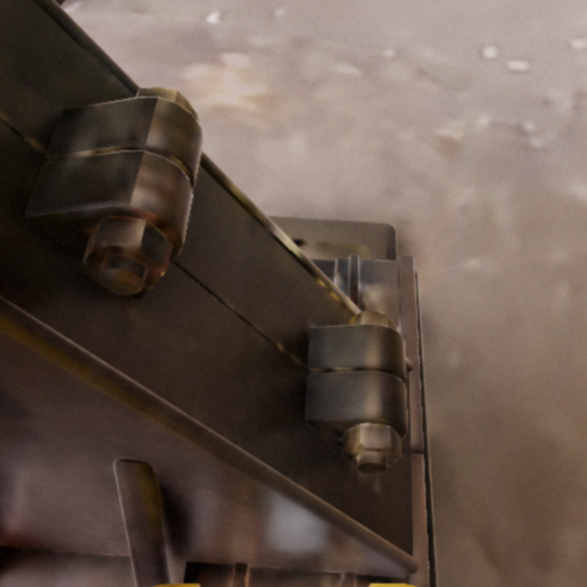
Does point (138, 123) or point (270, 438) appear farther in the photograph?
point (270, 438)

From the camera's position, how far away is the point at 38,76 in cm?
7.6

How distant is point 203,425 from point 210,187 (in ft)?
0.112

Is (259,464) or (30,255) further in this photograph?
(259,464)

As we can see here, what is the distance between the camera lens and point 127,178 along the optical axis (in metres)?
0.069

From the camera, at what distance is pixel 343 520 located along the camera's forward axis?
102 millimetres

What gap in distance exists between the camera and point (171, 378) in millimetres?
81

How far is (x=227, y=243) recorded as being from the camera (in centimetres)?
9.8

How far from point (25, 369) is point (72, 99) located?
0.031 m

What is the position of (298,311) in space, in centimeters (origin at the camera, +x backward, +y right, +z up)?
(-10.9, 0.1, -0.3)

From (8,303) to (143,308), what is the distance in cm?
1.8

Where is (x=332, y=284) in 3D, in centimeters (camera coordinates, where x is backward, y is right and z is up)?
(-12.0, 0.7, 0.2)

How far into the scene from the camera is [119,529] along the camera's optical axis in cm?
10.8

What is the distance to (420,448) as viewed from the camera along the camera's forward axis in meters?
0.130

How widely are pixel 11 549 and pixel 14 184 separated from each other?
7.7cm

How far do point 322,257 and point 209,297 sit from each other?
0.149m

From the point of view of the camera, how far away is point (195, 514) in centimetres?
10.0

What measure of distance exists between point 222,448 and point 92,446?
15mm

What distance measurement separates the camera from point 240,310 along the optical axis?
0.315 ft

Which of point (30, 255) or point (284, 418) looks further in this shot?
point (284, 418)

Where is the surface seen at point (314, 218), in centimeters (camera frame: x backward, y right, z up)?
(-25.3, 0.7, 2.7)
